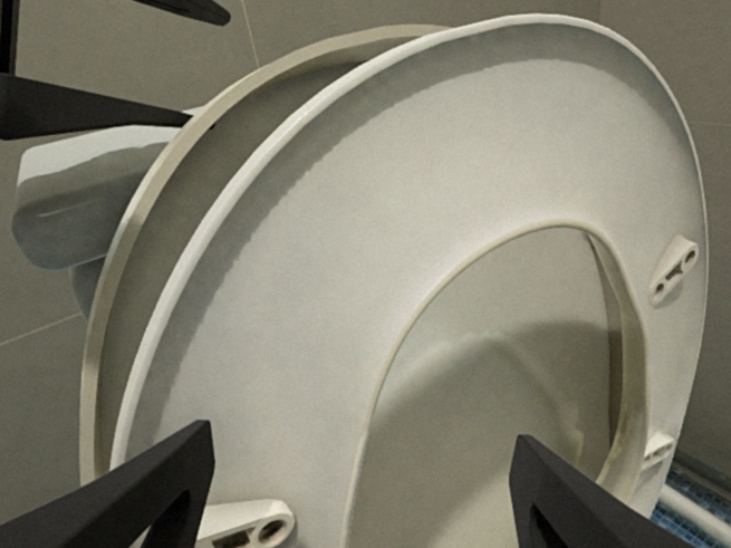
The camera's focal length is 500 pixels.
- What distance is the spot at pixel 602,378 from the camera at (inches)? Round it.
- About 15 in.
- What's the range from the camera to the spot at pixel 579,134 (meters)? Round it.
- About 0.19 m.
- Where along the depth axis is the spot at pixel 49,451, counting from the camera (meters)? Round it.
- About 0.52 m.
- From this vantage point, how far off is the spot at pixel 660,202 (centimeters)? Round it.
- About 24 cm.
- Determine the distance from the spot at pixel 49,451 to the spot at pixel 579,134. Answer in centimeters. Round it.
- About 58 cm.
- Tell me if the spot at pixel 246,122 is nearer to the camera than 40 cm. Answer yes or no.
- Yes.
